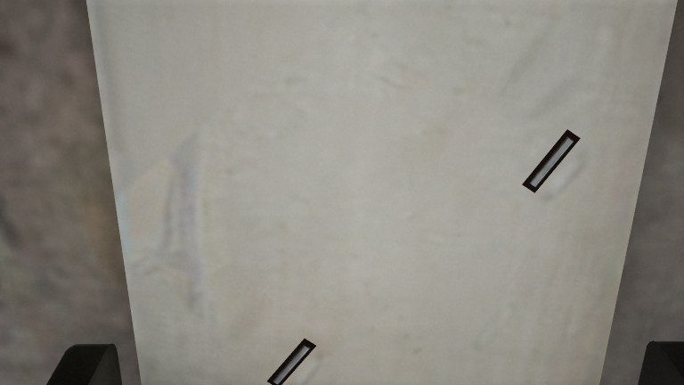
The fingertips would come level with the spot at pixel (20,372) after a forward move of 22 millimeters.
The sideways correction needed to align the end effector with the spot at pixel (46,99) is 64 millimeters left.
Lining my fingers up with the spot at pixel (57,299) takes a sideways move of 70 millimeters left.
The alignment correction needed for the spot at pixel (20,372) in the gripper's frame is 82 millimeters left and 24 millimeters down.
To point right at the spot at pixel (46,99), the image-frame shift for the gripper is up.
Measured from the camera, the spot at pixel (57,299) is 145 millimeters away.
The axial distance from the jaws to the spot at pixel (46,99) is 21 millimeters.
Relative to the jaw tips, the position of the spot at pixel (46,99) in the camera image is higher.
